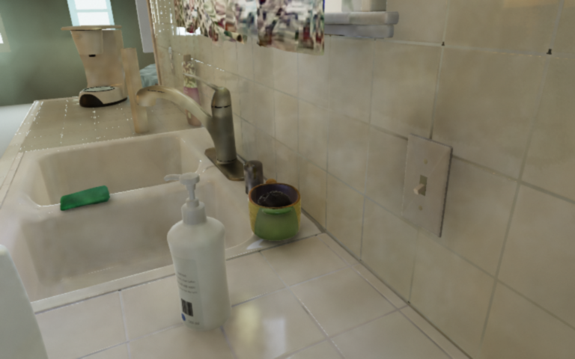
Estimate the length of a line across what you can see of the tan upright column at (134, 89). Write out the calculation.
True size ≈ 27.9 cm
Edges: (128, 47), (142, 133)
Apparent size = √((142 − 128)² + (133 − 47)²) = 87 px
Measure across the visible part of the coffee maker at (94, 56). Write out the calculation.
True size ≈ 34.3 cm
Edges: (91, 25), (99, 107)
Apparent size = √((99 − 91)² + (107 − 25)²) = 82 px
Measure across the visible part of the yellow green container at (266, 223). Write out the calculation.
True size ≈ 9.2 cm
Edges: (248, 209), (300, 209)
Apparent size = 300 − 248 = 52 px
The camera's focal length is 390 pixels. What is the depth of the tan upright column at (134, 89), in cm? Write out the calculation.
Distance = focal length × true size / apparent size = 390 × 27.9 / 87 = 125.1 cm
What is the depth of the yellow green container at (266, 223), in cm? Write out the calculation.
Distance = focal length × true size / apparent size = 390 × 9.2 / 52 = 69.0 cm
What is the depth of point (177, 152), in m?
1.333
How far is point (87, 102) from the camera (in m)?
1.738
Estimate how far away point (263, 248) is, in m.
0.673
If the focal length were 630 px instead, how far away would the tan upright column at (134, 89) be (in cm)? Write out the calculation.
Distance = focal length × true size / apparent size = 630 × 27.9 / 87 = 202.0 cm
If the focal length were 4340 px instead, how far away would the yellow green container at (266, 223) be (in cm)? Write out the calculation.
Distance = focal length × true size / apparent size = 4340 × 9.2 / 52 = 767.8 cm
